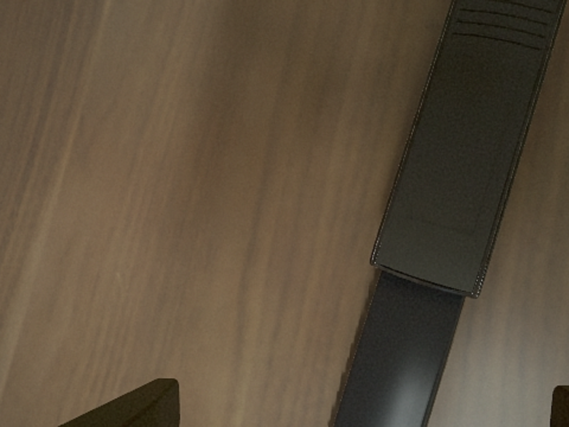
Q: Which is further off, the spot at column 436, row 286 or the spot at column 56, row 392?
A: The spot at column 56, row 392.
Q: Give me the range from the camera to the spot at column 473, row 216.
A: 6.7 inches.
Q: The spot at column 308, row 216 is how far from the camera?
A: 8.8 inches.
Q: Along the viewing direction, how far away is the spot at column 242, row 94?
A: 9.5 inches.
Q: Can you tell how far the spot at column 134, row 212 is from the camera?
A: 9.7 inches.
Q: How far would I have to move to get from the spot at column 242, row 94 to the spot at column 473, row 216 in a straight line?
A: 4.8 inches.
Q: Give me the direct distance from the spot at column 187, row 115 to the spot at column 436, row 286.
A: 5.5 inches.
Q: distance from camera to the spot at column 187, row 115?
A: 9.7 inches.
